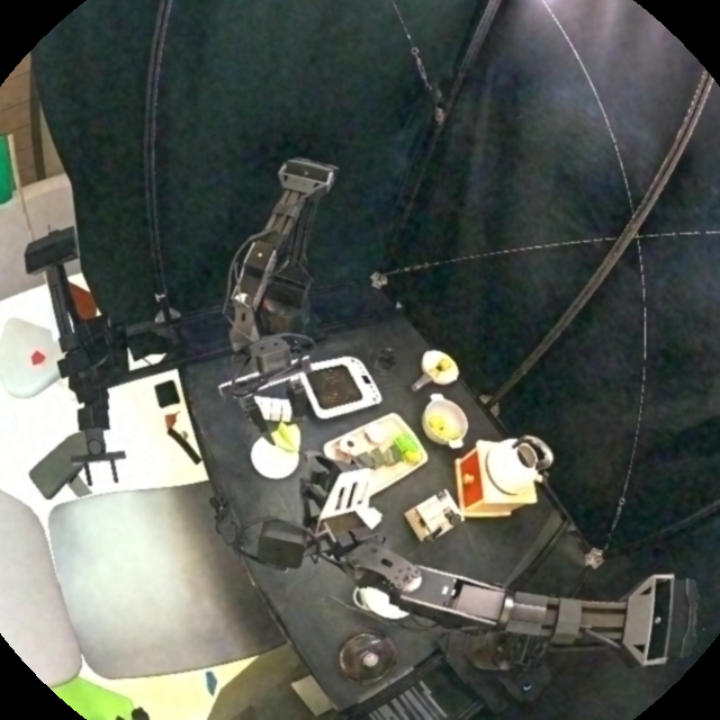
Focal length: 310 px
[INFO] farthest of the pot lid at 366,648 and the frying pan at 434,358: the frying pan
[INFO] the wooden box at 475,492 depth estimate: 61.3 centimeters
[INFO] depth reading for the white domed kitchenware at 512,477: 54.7 centimeters
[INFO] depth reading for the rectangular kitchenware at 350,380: 76.5 centimeters
